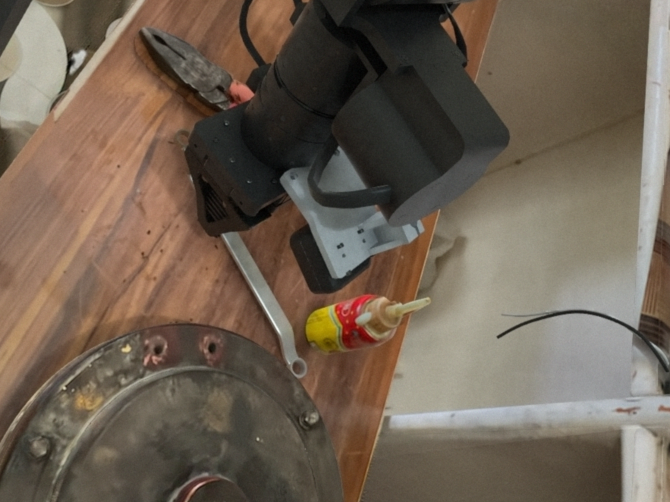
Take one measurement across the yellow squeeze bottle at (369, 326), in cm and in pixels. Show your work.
Actual size ~ 3.7 cm
Endpoints: (364, 295), (374, 347)
Size in the image = sqrt((374 - 364)**2 + (347 - 295)**2) = 53 px
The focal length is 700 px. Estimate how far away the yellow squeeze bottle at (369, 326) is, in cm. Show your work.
Depth = focal length * actual size / size in the image = 700 * 3.7 / 53 = 48.9 cm
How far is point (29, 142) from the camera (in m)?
0.471
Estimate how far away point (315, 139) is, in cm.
40.1
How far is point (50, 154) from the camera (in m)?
0.476
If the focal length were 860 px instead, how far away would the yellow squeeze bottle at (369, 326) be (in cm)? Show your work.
Depth = focal length * actual size / size in the image = 860 * 3.7 / 53 = 60.0 cm
